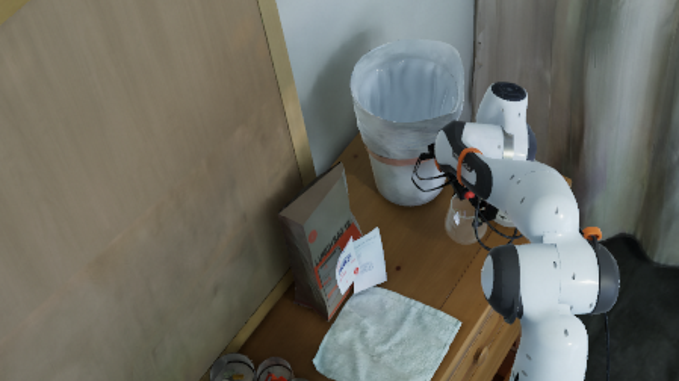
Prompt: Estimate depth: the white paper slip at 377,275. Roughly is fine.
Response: Roughly 8 feet.

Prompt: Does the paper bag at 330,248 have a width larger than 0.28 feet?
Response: Yes.

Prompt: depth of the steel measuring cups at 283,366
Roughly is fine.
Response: Roughly 8 feet.

